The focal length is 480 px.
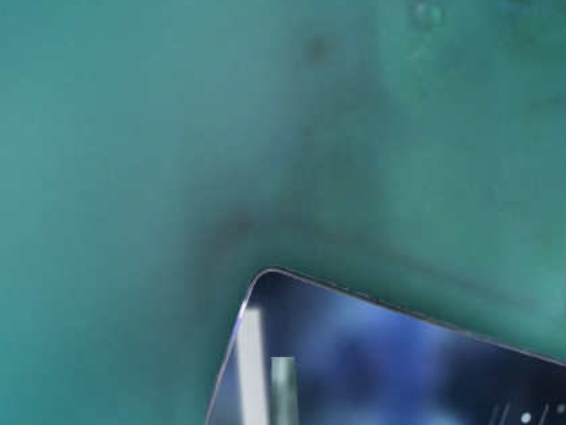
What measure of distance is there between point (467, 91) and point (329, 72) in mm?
64

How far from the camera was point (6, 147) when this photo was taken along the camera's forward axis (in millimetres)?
208

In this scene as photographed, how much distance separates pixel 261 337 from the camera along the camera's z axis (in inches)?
7.23

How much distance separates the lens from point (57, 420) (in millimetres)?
195

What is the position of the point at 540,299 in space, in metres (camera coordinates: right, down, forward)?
(0.117, 0.039, 0.193)

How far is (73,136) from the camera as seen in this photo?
207mm

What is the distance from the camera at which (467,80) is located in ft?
0.67

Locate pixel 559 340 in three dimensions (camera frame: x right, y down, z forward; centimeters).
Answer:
(12.8, 5.9, 19.1)

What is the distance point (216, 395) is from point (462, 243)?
4.78 inches

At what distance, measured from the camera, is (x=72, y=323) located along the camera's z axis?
7.83 inches

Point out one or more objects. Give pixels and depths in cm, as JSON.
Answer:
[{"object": "black phone", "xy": [479, 410], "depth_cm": 17.8}]

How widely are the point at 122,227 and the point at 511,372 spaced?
0.18 meters

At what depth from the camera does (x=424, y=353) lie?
18.1 cm

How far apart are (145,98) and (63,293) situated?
96mm

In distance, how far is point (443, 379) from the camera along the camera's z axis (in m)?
0.18
